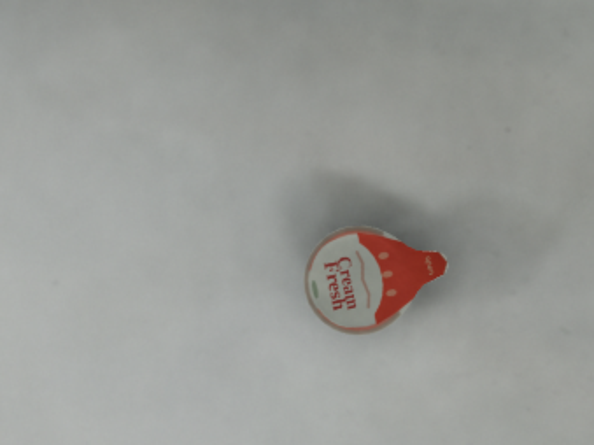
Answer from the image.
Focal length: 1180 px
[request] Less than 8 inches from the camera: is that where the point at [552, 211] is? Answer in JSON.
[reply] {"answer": false}
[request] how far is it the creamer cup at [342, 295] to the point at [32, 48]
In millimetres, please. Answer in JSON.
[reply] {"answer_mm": 153}
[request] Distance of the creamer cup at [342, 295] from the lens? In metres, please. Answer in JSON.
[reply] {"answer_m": 0.378}
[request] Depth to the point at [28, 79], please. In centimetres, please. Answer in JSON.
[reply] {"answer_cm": 43.4}
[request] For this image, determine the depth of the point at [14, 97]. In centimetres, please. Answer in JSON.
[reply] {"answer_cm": 43.5}
